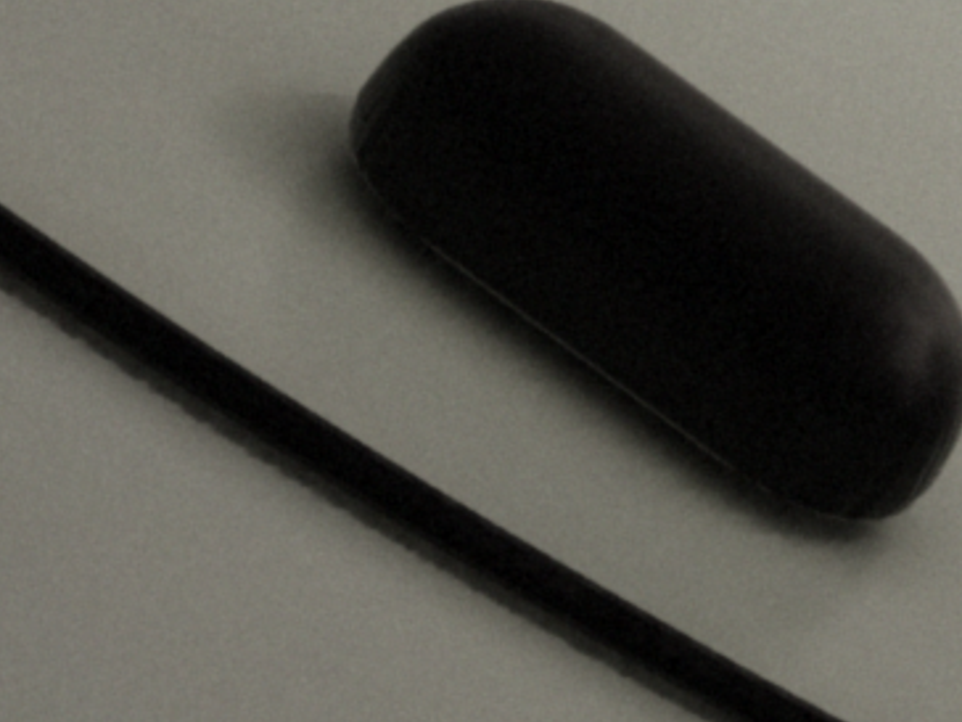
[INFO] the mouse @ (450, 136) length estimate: 10.4cm
